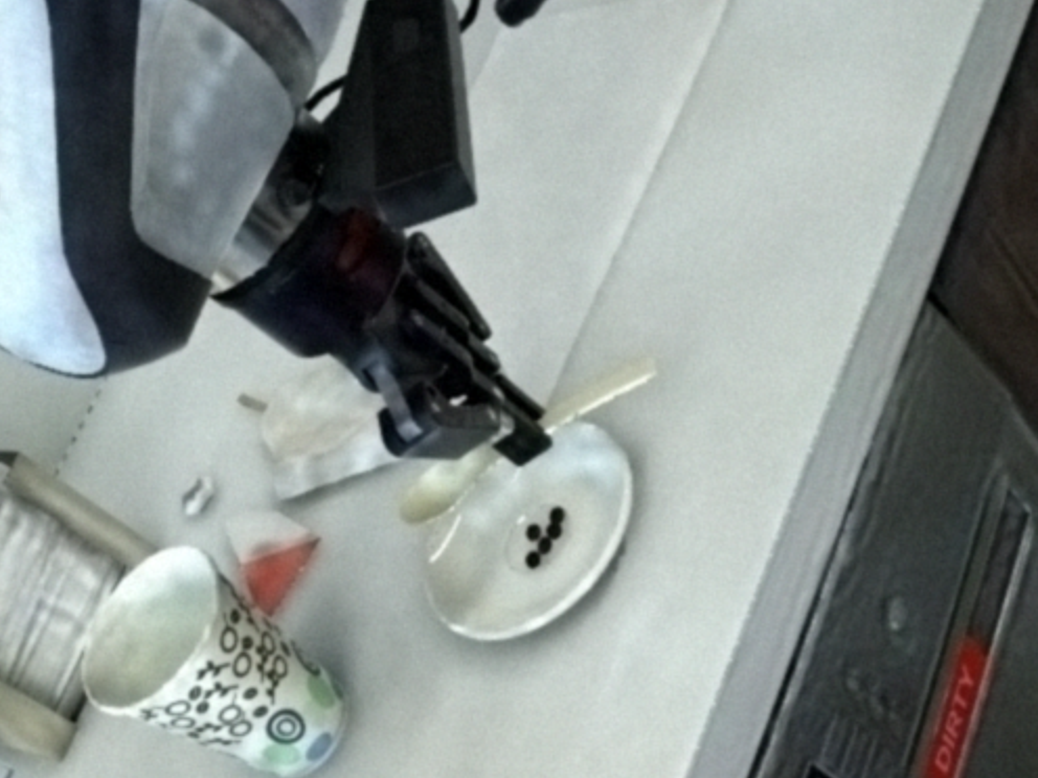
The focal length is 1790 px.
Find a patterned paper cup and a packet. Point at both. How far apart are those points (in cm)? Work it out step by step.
Patterned paper cup: at (141, 666), depth: about 88.5 cm
Packet: at (273, 538), depth: about 100.2 cm
Difference across the image: about 8.5 cm
Depth difference = 100.2 - 88.5 = 11.7 cm
Total distance = sqrt(difference across the image^2 + depth difference^2) = sqrt(8.5^2 + 11.7^2) = 14.5 cm
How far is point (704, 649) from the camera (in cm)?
78.1
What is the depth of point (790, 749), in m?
0.800
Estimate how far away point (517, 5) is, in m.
0.673
